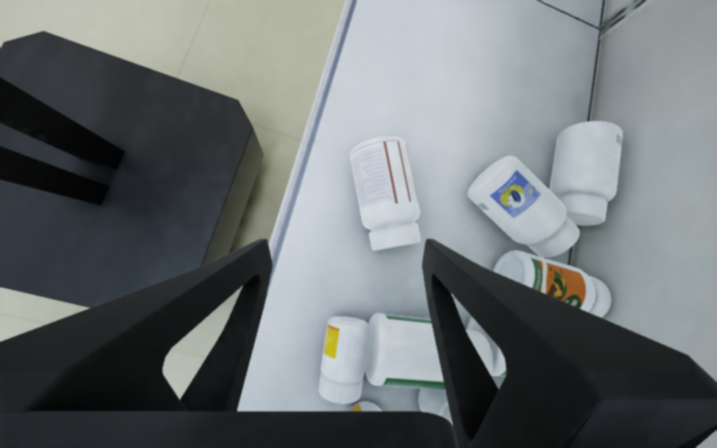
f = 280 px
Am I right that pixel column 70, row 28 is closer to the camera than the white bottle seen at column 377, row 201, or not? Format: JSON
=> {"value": false}
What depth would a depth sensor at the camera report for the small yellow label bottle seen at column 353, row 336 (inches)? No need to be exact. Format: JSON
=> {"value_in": 8}
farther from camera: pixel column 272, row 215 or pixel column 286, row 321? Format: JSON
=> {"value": "pixel column 272, row 215"}
